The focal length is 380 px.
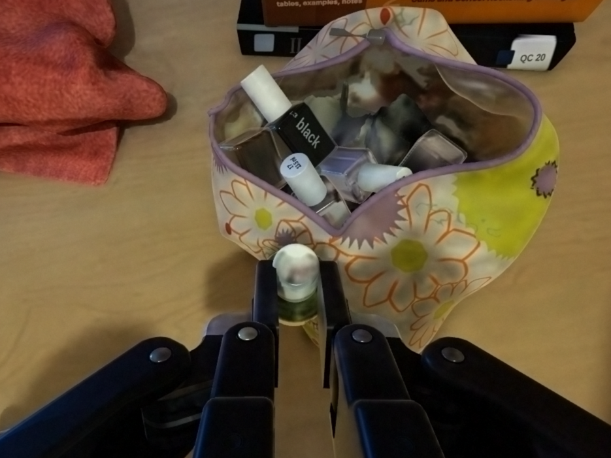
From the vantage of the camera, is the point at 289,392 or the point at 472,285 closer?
the point at 472,285

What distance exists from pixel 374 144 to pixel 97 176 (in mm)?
217

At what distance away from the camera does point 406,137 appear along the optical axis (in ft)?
0.793

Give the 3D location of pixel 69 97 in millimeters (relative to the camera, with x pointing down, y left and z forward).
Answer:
(-89, 160, 243)

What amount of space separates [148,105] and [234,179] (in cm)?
12.6

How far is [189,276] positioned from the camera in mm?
269

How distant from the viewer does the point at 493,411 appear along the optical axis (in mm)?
73

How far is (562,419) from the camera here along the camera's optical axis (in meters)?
0.069

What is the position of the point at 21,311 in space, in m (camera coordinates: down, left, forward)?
(0.060, 0.207, 0.259)

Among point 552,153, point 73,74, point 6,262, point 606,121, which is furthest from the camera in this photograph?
point 606,121

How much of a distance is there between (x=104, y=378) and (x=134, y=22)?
1.230ft

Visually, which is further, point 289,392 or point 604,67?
point 604,67

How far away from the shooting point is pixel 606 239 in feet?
0.933

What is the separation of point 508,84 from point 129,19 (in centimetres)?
33.5

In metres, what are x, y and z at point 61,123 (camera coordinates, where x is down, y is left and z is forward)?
(-0.076, 0.177, 0.260)

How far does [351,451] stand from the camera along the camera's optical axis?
66mm

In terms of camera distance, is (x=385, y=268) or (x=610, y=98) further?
(x=610, y=98)

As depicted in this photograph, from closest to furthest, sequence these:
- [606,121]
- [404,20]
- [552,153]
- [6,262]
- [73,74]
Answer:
[552,153] < [404,20] < [73,74] < [6,262] < [606,121]

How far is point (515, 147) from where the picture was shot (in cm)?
27.1

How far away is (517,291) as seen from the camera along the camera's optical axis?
10.67 inches

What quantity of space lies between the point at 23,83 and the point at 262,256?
0.199 metres

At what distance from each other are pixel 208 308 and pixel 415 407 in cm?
21.8

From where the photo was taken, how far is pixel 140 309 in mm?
261
